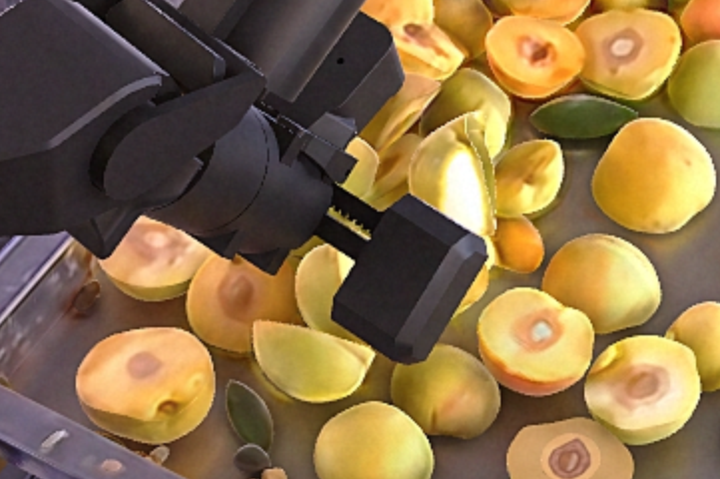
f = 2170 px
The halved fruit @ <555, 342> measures 6.5 centimetres across.
